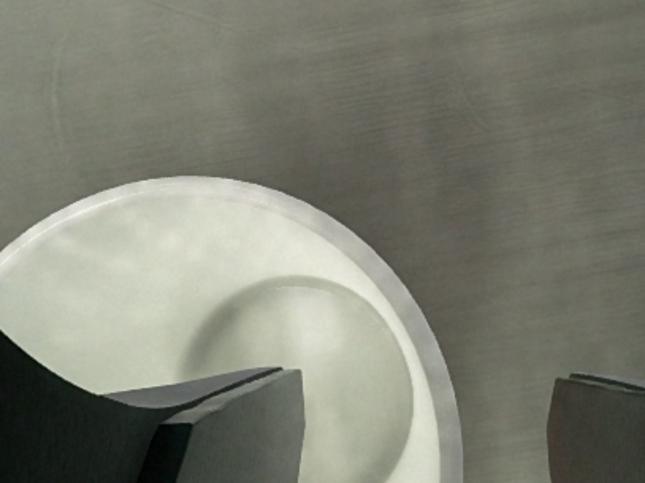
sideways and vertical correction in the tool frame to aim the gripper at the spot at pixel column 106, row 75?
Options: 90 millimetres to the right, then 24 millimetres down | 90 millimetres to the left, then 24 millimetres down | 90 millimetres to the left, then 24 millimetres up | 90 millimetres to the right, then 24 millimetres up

90 millimetres to the left, then 24 millimetres down

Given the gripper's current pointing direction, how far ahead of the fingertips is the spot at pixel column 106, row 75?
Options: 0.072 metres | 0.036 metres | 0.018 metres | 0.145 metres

0.145 metres

